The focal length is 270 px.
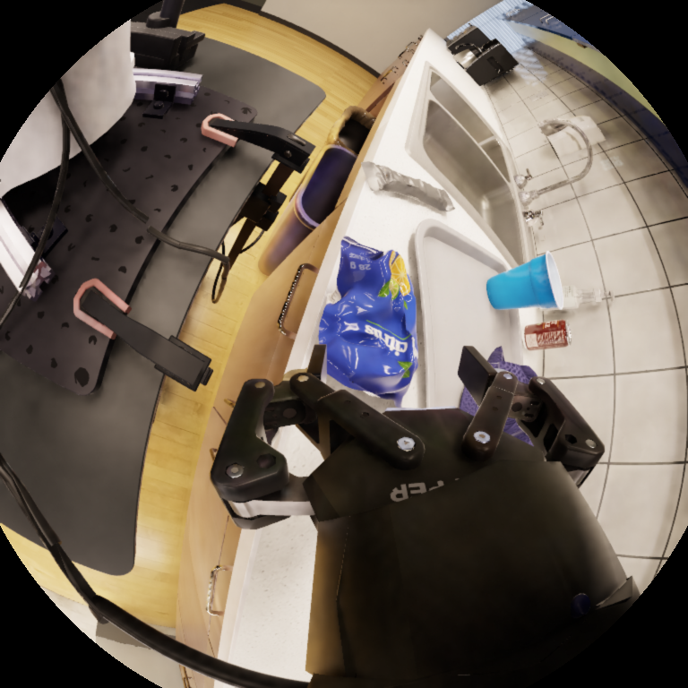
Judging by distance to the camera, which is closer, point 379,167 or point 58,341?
point 58,341

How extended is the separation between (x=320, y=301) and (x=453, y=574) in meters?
0.223

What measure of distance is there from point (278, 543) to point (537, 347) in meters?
0.561

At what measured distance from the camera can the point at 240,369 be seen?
603 mm

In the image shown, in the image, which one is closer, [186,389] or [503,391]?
[503,391]

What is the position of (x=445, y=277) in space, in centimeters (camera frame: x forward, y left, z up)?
(33.1, -13.5, 8.8)

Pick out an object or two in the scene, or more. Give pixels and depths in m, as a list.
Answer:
- faucet spout (578,176): 0.488 m
- blue snack bag (372,302): 0.191 m
- blue plastic cup (522,292): 0.337 m
- foil-wrapped bar (414,190): 0.301 m
- cabinet door (191,600): 0.392 m

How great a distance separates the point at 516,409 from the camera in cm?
11.3

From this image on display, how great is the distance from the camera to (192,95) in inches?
5.74

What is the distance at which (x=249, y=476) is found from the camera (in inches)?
2.57

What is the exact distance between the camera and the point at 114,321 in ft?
0.373

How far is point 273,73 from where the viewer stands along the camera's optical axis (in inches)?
8.70

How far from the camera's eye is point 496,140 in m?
0.758

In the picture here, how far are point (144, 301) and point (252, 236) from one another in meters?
1.039

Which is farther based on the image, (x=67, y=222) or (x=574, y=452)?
(x=67, y=222)

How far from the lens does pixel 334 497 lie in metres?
0.063

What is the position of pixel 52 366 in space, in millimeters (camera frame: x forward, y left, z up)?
(99, 190, -15)

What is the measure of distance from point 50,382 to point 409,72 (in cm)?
91.9
